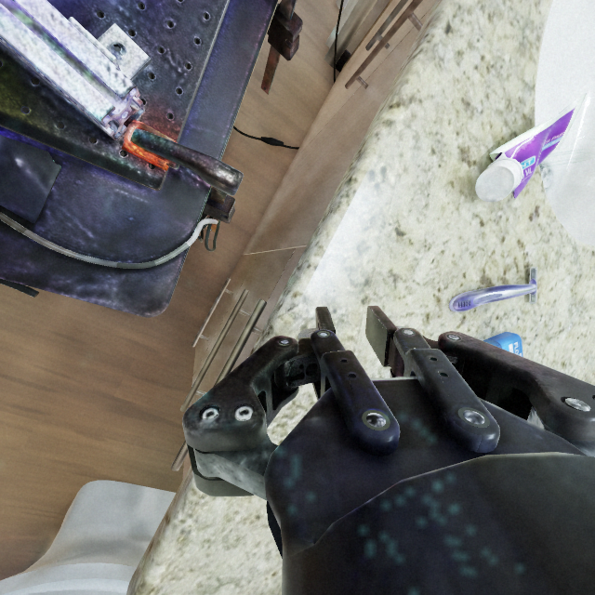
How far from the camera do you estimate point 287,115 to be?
1016 mm

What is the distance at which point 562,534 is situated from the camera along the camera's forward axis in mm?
29

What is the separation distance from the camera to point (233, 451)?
0.250 feet

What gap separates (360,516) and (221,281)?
1024 millimetres

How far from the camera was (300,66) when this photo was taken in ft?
3.307

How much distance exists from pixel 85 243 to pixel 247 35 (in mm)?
277

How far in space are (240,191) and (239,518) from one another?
97.6cm

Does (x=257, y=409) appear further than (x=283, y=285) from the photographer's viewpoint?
No

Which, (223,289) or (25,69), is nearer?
(25,69)

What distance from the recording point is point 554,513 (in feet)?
0.100

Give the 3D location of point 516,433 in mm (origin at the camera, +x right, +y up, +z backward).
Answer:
(59, -37, -73)

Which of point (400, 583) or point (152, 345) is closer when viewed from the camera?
point (400, 583)

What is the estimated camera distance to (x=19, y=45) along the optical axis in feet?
0.623

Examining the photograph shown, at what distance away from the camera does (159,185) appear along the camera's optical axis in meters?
0.268

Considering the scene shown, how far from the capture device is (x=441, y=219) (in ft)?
0.846

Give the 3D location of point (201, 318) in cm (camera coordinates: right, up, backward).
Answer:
(-36.3, -7.9, -100.8)

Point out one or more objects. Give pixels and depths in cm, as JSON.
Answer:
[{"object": "purple razor", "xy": [497, 291], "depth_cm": 27.0}]

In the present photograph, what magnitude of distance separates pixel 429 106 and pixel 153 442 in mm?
1246
